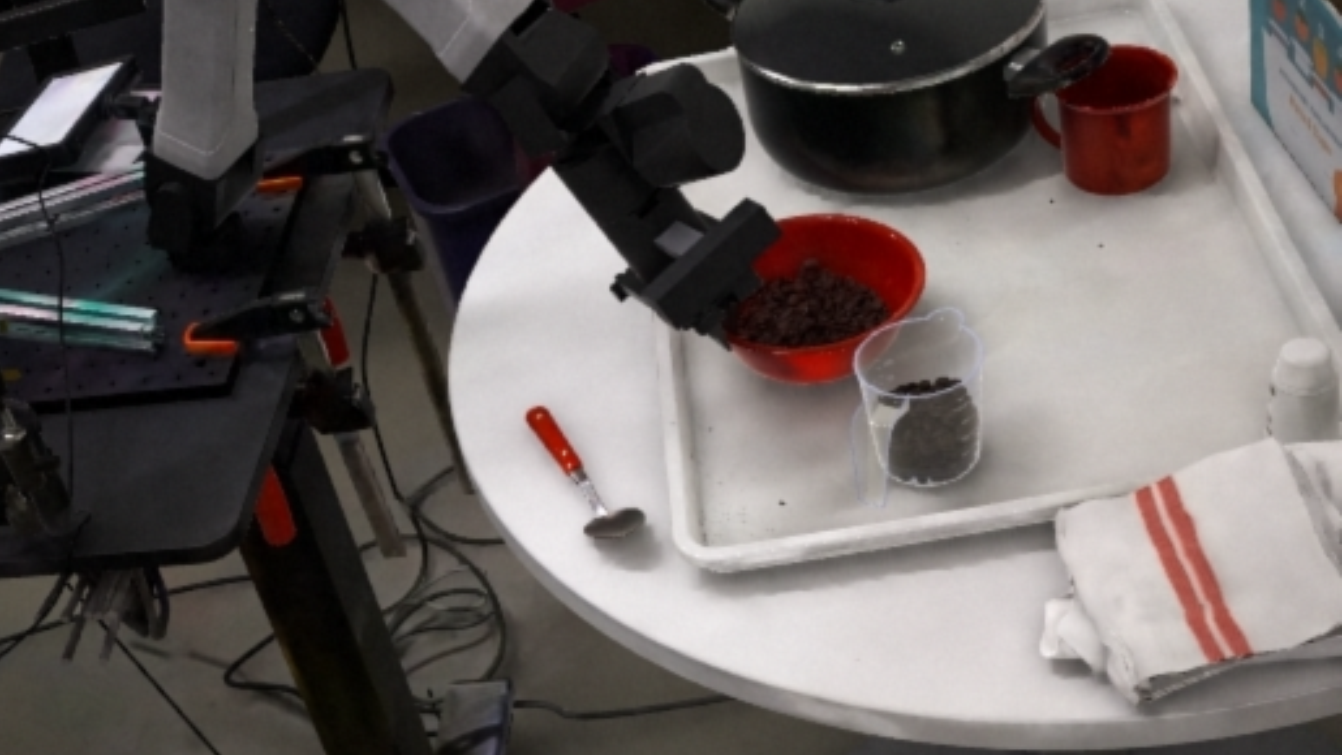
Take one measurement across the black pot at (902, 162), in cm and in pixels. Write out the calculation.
Physical size ≈ 25.7 cm
Edge pixels: (758, 138), (1076, 81)
Apparent size = √((1076 − 758)² + (138 − 81)²) = 323 px
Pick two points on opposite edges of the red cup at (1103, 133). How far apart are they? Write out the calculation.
Physical size ≈ 9.5 cm
Edge pixels: (1063, 160), (1172, 89)
Apparent size = √((1172 − 1063)² + (160 − 89)²) = 130 px
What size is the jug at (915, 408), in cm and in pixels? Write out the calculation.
Physical size ≈ 11.0 cm
Edge pixels: (912, 484), (920, 317)
Apparent size = √((920 − 912)² + (484 − 317)²) = 167 px
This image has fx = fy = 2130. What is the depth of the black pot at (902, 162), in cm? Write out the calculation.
Distance from the camera = focal length × physical size / apparent size = 2130 × 25.7 / 323 = 169.5 cm
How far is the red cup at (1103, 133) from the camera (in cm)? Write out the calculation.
Distance from the camera = focal length × physical size / apparent size = 2130 × 9.5 / 130 = 155.7 cm
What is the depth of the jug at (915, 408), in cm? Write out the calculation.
Distance from the camera = focal length × physical size / apparent size = 2130 × 11.0 / 167 = 140.3 cm
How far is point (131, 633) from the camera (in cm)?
263.9
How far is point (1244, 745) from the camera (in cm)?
211.3
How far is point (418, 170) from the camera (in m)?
2.76
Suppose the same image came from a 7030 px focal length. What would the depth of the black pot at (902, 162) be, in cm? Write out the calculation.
Distance from the camera = focal length × physical size / apparent size = 7030 × 25.7 / 323 = 559.4 cm
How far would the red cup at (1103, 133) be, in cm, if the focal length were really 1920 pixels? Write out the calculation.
Distance from the camera = focal length × physical size / apparent size = 1920 × 9.5 / 130 = 140.3 cm
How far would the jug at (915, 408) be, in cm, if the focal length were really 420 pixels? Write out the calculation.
Distance from the camera = focal length × physical size / apparent size = 420 × 11.0 / 167 = 27.7 cm
